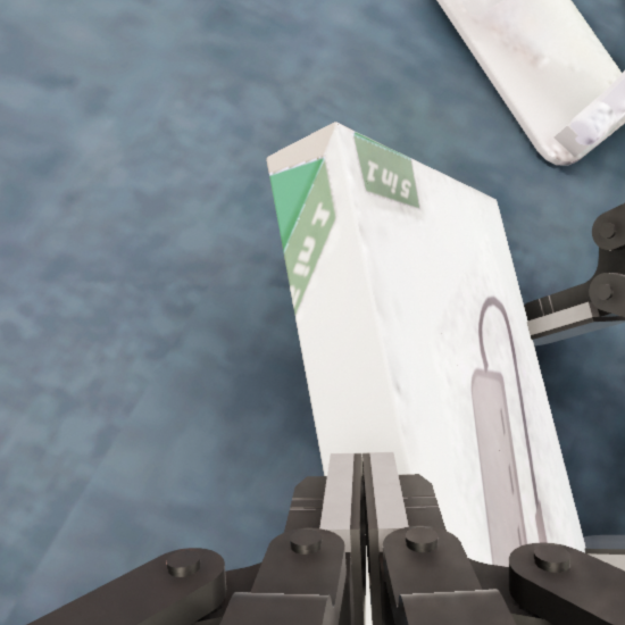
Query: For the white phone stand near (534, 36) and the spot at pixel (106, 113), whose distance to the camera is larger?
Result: white phone stand near (534, 36)
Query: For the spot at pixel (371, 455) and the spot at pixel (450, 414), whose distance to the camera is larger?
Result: spot at pixel (450, 414)
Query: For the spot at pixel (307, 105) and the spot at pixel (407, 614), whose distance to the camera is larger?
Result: spot at pixel (307, 105)
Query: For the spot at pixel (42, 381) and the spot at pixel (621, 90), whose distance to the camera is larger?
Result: spot at pixel (621, 90)
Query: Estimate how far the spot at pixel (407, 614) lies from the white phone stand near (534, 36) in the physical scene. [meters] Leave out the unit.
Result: 0.276
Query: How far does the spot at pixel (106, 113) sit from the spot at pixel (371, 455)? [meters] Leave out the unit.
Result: 0.166
